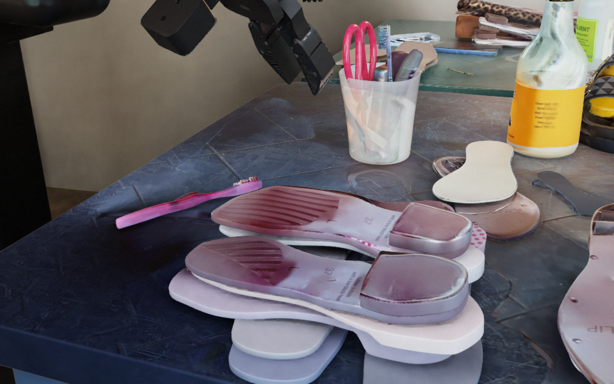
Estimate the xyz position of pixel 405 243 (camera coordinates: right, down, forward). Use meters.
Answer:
(0.085, 0.045, 0.586)

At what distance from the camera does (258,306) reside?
0.56 meters

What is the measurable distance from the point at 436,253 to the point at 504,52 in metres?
1.15

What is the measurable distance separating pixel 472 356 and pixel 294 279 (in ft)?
0.49

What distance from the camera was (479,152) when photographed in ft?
3.00

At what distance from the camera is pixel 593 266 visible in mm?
552

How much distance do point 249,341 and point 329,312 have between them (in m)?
0.07

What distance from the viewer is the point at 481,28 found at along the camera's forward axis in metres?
1.66

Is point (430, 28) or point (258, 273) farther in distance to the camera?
point (430, 28)

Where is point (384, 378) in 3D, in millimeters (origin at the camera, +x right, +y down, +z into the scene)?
(56, 136, 493)

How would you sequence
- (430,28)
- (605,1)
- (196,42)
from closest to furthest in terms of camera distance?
(196,42), (605,1), (430,28)

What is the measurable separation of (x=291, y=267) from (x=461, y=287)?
148 mm

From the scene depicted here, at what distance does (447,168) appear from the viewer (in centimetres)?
87.9

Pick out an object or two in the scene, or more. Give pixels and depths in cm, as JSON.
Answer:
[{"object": "pink toothbrush", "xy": [157, 210], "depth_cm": 76.5}, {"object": "red handled scissors", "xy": [360, 53], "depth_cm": 89.9}, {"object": "translucent plastic tub", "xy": [394, 111], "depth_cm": 88.1}, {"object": "leopard print roll", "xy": [463, 8], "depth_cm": 171.0}, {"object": "glue bottle", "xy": [561, 53], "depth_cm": 86.2}]

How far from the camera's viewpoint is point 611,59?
1.00 m

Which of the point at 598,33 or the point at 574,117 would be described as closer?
the point at 574,117

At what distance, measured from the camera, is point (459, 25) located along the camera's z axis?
1.74 m

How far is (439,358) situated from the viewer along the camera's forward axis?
505 mm
